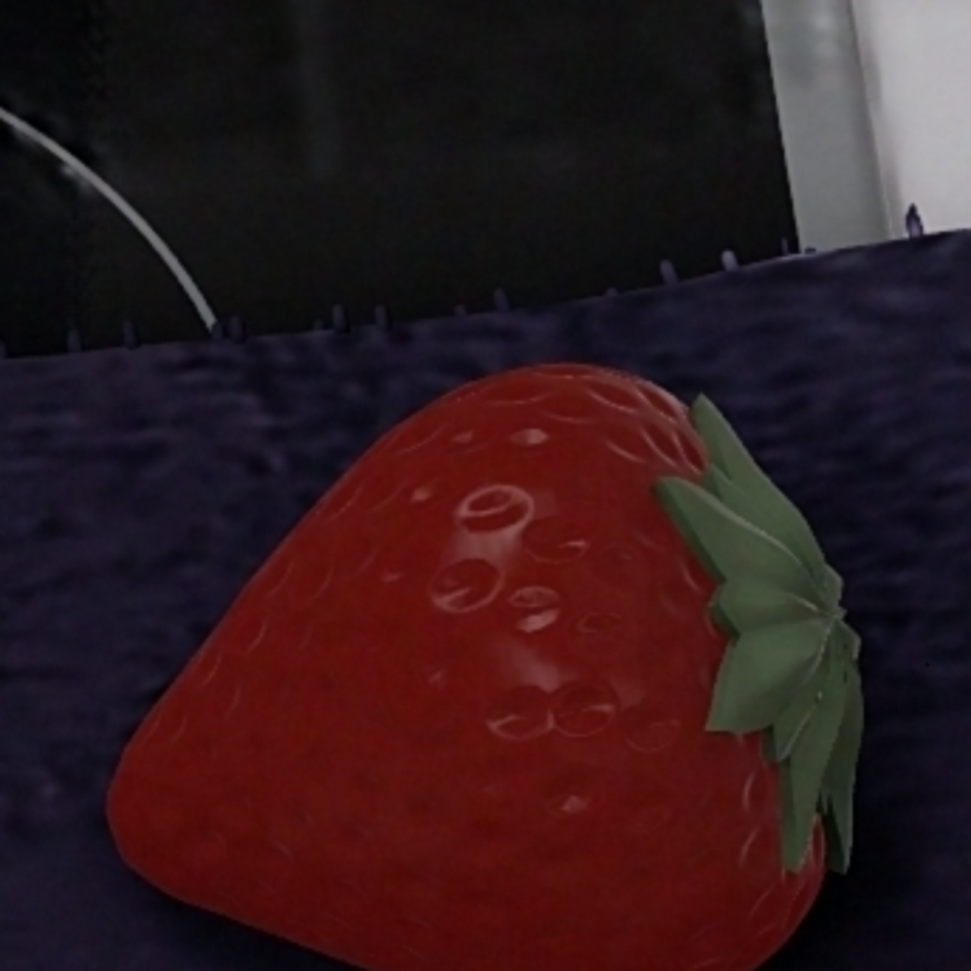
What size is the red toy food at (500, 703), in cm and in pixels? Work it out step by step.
Real size: about 4.0 cm
Edge pixels: (296, 525), (779, 948)
Apparent size = sqrt((779 - 296)^2 + (948 - 525)^2) = 642 px
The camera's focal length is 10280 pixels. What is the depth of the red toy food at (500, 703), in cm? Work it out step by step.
Distance = focal length * real size / apparent size = 10280 * 4.0 / 642 = 64.0 cm
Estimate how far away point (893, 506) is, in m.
0.679
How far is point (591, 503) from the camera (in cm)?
62.5
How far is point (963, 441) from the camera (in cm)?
68.3
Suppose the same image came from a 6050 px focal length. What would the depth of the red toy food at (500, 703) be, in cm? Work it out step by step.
Distance = focal length * real size / apparent size = 6050 * 4.0 / 642 = 37.7 cm
